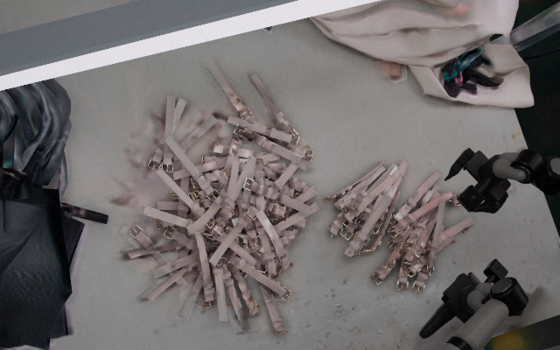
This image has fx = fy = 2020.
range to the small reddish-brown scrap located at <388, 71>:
15 ft
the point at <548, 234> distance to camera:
15 ft
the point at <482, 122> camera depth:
15 ft
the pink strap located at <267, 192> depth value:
14 ft
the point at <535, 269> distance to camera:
15 ft
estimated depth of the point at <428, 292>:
15 ft
